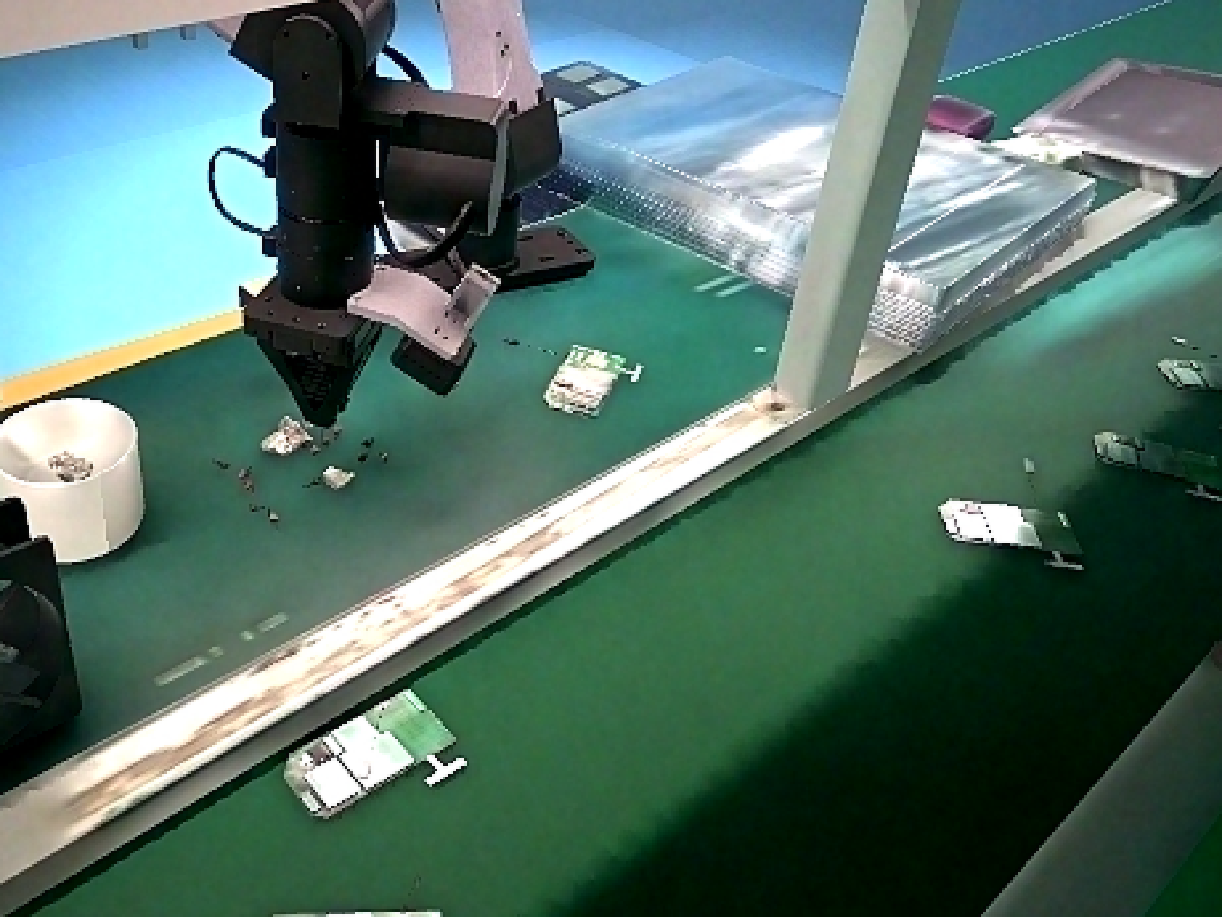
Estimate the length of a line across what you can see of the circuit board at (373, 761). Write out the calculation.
Real span ≈ 9.0 cm
Opposite edges: (300, 803), (442, 724)
Span in the image = √((442 − 300)² + (803 − 724)²) = 162 px
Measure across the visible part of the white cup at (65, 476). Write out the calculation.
Real span ≈ 10.4 cm
Opposite edges: (58, 400), (73, 561)
Span in the image = √((73 − 58)² + (561 − 400)²) = 162 px
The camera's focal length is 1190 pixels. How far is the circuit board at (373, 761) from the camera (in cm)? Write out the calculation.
Depth = focal length × real span ÷ span in the image = 1190 × 9.0 ÷ 162 = 66.1 cm
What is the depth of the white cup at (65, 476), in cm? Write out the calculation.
Depth = focal length × real span ÷ span in the image = 1190 × 10.4 ÷ 162 = 76.4 cm
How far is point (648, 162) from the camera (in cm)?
113.3
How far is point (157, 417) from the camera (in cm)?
84.4
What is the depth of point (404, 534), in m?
0.76
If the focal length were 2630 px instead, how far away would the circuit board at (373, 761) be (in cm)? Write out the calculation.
Depth = focal length × real span ÷ span in the image = 2630 × 9.0 ÷ 162 = 146.1 cm
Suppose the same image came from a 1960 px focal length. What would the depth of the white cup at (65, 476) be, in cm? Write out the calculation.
Depth = focal length × real span ÷ span in the image = 1960 × 10.4 ÷ 162 = 125.8 cm
